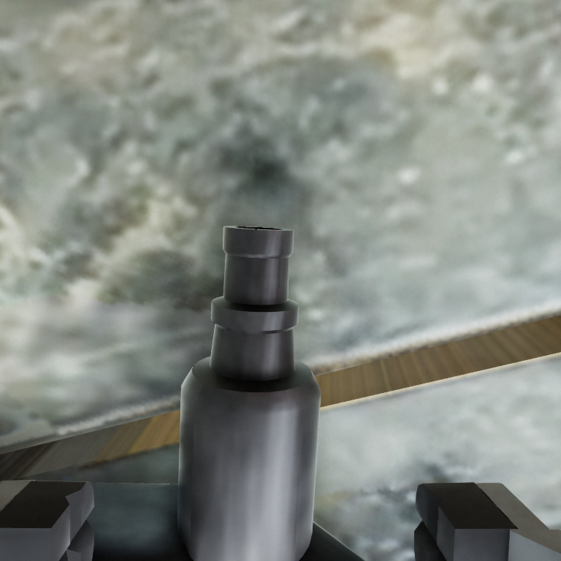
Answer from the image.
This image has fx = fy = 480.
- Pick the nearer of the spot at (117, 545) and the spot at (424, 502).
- The spot at (424, 502).
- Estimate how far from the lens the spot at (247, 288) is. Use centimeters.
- 10.2 cm.
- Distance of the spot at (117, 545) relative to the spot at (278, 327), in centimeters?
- 6.2 cm.
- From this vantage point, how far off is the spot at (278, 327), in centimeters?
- 10.2 cm.
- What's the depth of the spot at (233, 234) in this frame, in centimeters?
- 10.1 cm.
